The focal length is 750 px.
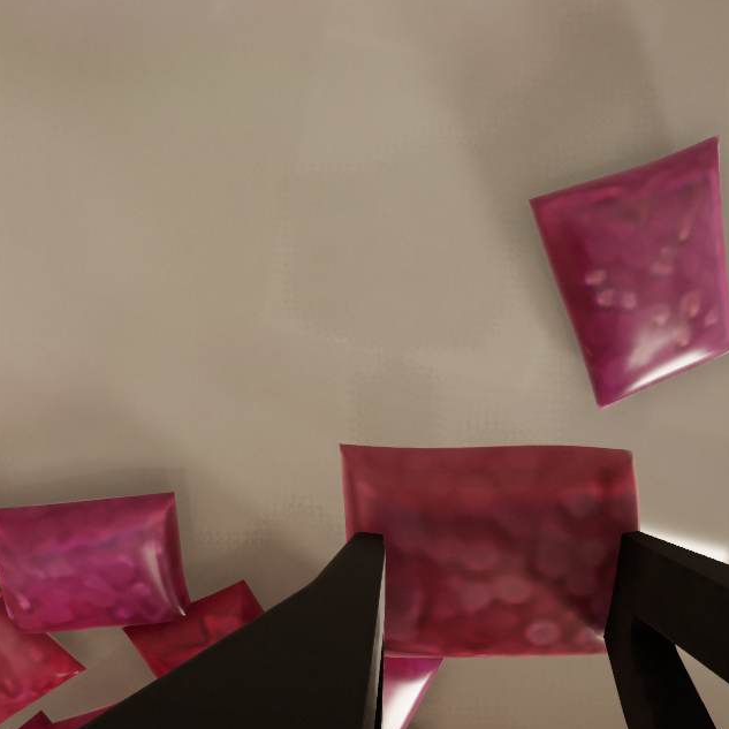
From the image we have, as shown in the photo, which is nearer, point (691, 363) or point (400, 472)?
point (400, 472)

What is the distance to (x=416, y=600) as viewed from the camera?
0.106 m

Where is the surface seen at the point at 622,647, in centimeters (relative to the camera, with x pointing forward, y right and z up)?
(10.4, 3.6, -3.9)

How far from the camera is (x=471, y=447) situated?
0.105 metres

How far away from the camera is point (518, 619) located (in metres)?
0.108

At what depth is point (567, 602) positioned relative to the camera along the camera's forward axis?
0.107 metres

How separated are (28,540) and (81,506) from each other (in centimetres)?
1.4

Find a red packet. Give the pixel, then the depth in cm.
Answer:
[505,568], 10.3 cm

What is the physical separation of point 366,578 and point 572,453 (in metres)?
0.038

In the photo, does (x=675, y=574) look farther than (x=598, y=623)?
No

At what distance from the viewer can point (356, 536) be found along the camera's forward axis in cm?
10.2

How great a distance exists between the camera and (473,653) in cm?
11.2

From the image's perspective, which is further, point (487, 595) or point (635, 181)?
point (635, 181)

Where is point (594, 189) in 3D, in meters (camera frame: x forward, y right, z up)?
(0.155, 0.048, 0.036)

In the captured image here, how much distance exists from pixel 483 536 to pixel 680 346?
8.8 cm

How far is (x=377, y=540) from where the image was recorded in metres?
0.099

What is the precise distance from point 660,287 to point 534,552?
8.1cm

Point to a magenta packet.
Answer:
(657,303)

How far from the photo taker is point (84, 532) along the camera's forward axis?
0.584 feet
